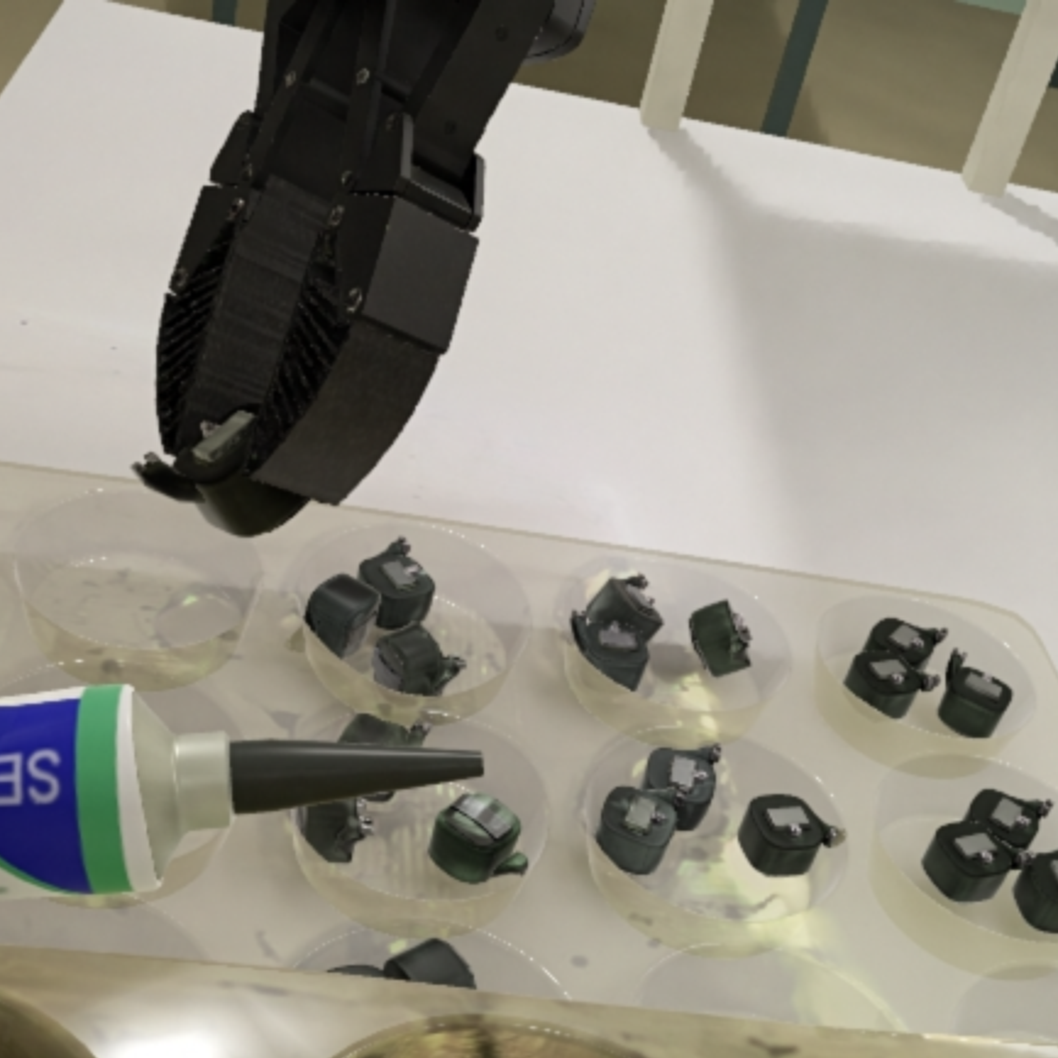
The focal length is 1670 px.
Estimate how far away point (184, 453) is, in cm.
40.9
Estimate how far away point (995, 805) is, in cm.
71.2
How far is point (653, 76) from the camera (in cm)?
133.7
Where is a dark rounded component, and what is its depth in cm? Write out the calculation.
Position in the image: (978, 695)
Endpoints: (945, 684), (1002, 715)
Apparent size = √((1002 − 945)² + (715 − 684)²) = 65 px
Actual size ≈ 2.9 cm
Depth = focal length × actual size / apparent size = 1670 × 2.9 / 65 = 74.5 cm
